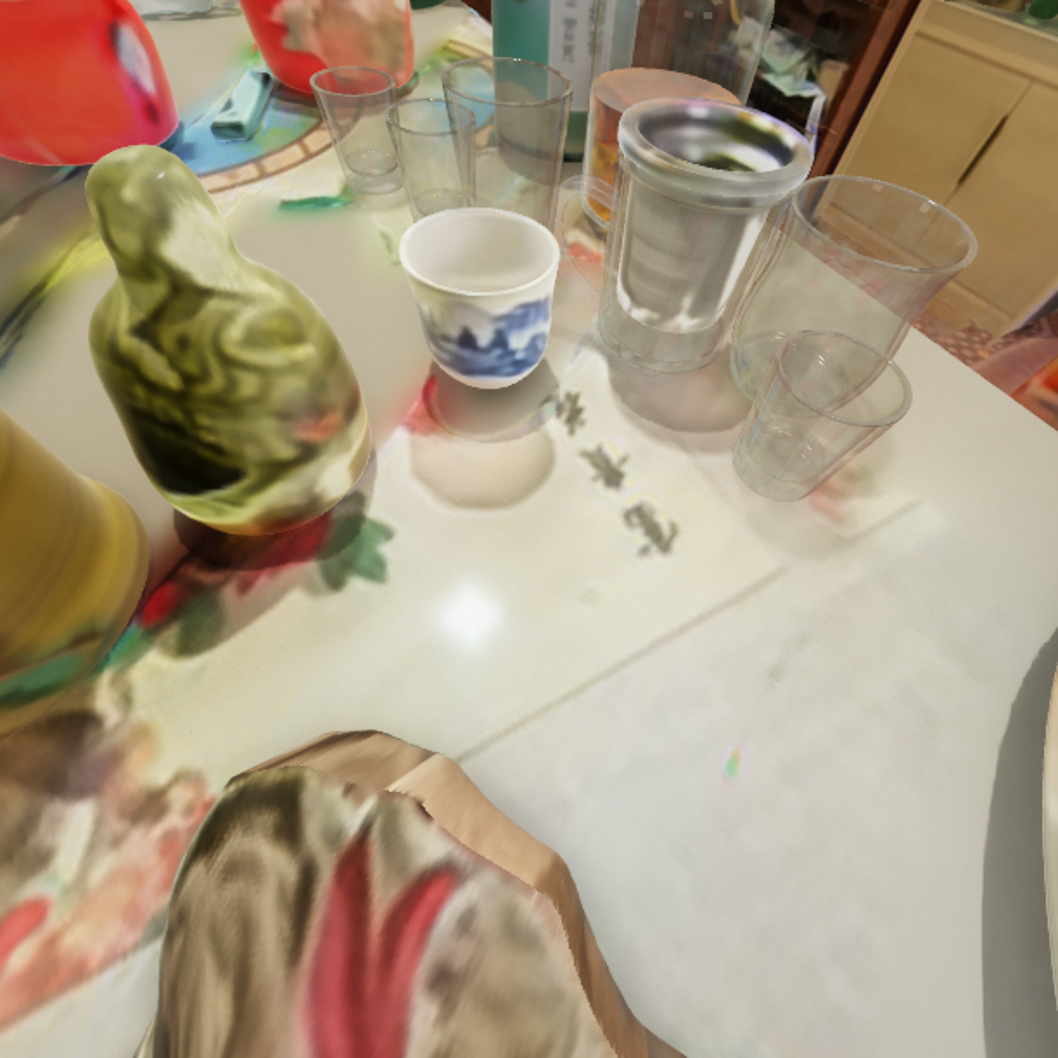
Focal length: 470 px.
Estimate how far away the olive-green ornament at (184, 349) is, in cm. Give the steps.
Actual span ≈ 6.2 cm
Endpoints: (104, 390), (302, 290)
Span in pixels = sqrt((302 - 104)^2 + (390 - 290)^2) = 222 px
Depth = focal length * actual span / span in pixels = 470 * 6.2 / 222 = 13.1 cm
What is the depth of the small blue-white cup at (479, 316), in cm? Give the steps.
Actual span ≈ 7.6 cm
Endpoints: (479, 207), (479, 386)
Span in pixels = 386 - 207 = 179 px
Depth = focal length * actual span / span in pixels = 470 * 7.6 / 179 = 20.0 cm
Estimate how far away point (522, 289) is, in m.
0.175
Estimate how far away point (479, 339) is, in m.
0.189
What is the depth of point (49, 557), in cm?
12.9
